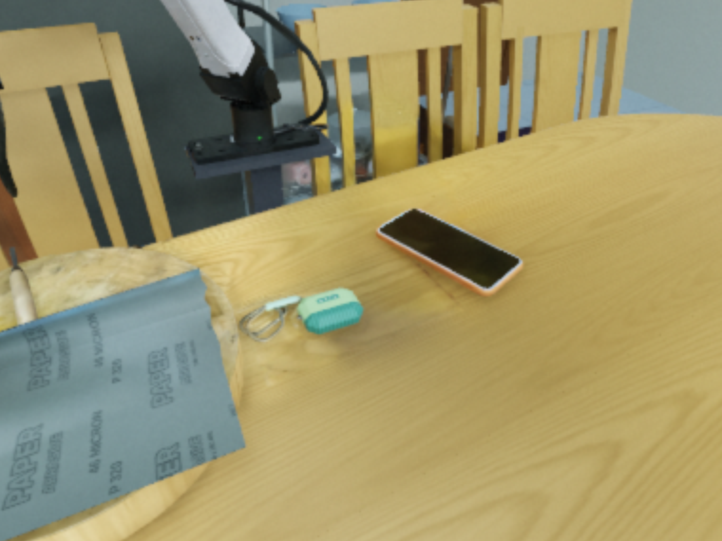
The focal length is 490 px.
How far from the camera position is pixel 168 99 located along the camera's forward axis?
1370mm

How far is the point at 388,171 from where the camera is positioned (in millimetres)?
1061

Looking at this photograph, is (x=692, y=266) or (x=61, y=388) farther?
(x=692, y=266)

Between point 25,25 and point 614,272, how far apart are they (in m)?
1.373

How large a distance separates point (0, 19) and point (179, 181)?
1.967 feet

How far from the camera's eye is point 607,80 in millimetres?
1221

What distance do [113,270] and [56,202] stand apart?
486 mm

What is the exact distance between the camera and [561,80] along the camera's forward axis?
115.1 centimetres

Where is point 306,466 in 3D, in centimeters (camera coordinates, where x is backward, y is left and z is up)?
(-37.6, 4.3, -15.2)

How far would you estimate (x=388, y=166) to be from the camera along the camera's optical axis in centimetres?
105.5

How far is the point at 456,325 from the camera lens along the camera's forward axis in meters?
0.504

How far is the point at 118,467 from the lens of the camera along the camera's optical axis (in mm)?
306

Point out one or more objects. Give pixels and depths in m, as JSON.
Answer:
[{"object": "phone", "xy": [481, 264], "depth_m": 0.567}, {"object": "grey sandpaper sheet", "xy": [103, 371], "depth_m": 0.376}, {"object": "wooden chair", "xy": [46, 171], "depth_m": 0.813}]

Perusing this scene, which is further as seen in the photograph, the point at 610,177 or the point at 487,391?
the point at 610,177

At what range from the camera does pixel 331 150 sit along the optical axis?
0.771 metres

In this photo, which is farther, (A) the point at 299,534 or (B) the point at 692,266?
(B) the point at 692,266

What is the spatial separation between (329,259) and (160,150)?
110.4 cm

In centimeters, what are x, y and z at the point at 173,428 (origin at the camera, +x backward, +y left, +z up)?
(-33.3, 13.3, -11.1)
